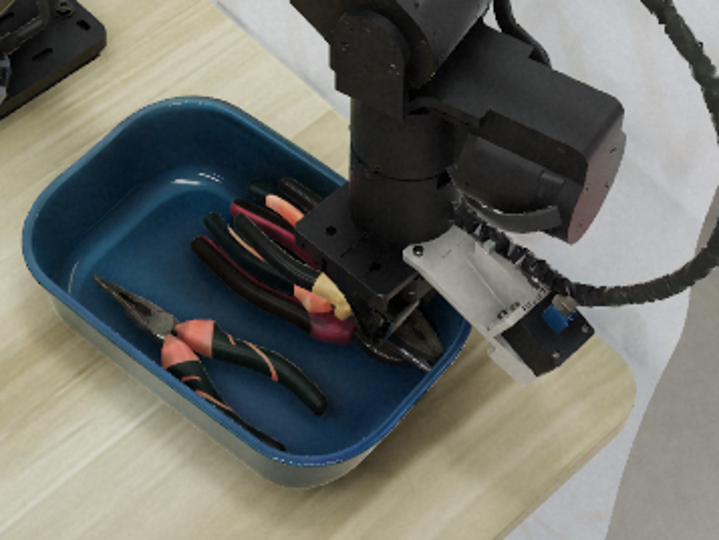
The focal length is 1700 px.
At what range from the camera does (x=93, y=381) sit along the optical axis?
0.962 metres

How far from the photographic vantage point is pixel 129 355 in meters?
0.901

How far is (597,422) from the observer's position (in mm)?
966

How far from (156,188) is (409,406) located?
234 mm

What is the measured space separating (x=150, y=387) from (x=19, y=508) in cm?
9.5

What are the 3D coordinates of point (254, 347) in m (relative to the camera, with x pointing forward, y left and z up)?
(0.959, 0.059, -0.043)

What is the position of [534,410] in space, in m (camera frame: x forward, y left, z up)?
(0.968, -0.098, -0.078)

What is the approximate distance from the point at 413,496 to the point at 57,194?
26.1 centimetres

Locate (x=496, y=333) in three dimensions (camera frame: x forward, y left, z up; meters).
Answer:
(0.839, -0.067, -0.031)

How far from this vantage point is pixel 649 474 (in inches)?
70.27

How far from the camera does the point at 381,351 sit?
96.5 centimetres

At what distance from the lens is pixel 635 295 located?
0.789m

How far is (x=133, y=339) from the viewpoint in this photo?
0.975m

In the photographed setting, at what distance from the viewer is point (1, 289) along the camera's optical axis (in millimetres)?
992

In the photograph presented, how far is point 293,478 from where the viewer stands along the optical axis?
90.6 centimetres

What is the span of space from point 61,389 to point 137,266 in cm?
8.9

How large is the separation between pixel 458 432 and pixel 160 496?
0.553ft

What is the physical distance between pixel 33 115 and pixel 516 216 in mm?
415
